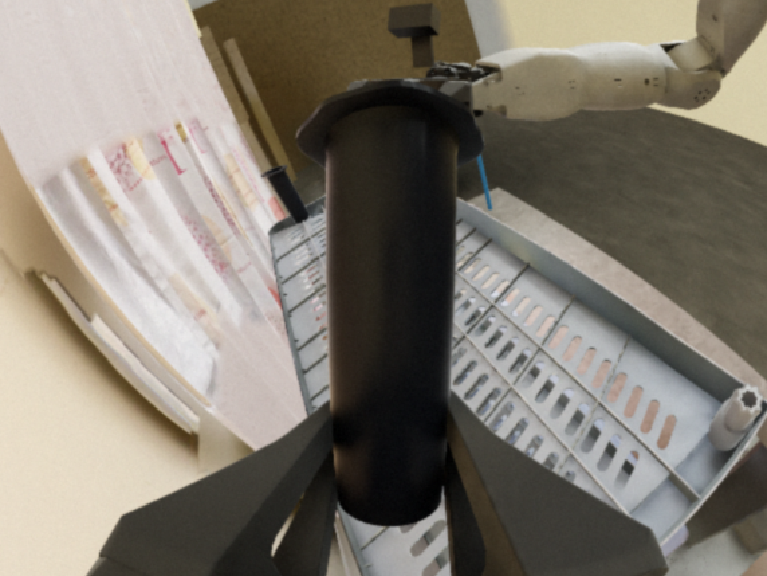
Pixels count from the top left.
Q1. How should the jaws travel relative to themselves to get to the grey plastic shelf rack near (703,395)?
A: 22 centimeters to the right, 7 centimeters up, 7 centimeters forward
B: 22 centimeters to the right, 7 centimeters down, 7 centimeters forward
C: 22 centimeters to the left, 7 centimeters down, 7 centimeters forward
D: 22 centimeters to the left, 7 centimeters up, 7 centimeters forward
A1. B: 22 centimeters to the right, 7 centimeters down, 7 centimeters forward

